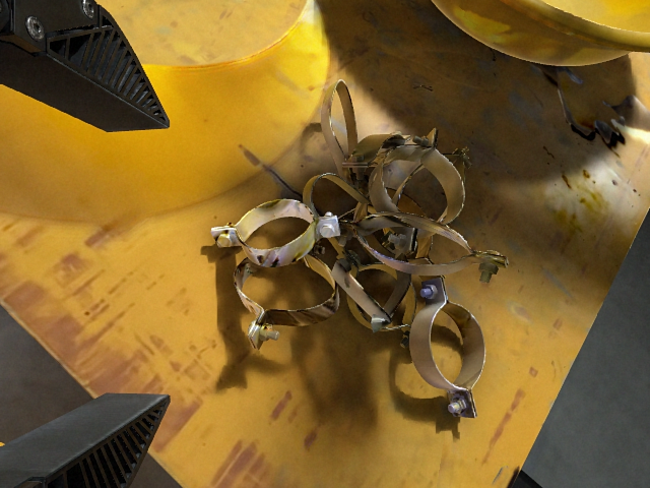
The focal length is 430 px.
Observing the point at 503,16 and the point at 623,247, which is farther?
the point at 623,247

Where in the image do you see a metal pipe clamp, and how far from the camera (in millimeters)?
(470, 358), 344 millimeters

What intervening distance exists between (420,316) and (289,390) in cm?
11.1

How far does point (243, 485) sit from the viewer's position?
0.280m

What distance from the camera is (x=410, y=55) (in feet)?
1.563

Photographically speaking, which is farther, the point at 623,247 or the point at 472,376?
the point at 623,247

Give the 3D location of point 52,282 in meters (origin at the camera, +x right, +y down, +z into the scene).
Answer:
(-0.189, 0.026, 0.299)

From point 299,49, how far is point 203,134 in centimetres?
14.6

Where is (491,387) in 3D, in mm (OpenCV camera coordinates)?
(134, 116, 347)

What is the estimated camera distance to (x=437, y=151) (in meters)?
0.349

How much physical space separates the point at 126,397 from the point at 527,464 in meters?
1.427

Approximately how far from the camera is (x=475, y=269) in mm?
388

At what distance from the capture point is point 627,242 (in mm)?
446

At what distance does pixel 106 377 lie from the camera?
0.285 metres

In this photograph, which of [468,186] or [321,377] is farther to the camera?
[468,186]

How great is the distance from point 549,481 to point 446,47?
4.310 ft

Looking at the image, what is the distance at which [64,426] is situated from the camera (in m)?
0.135

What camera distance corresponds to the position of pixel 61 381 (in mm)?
379
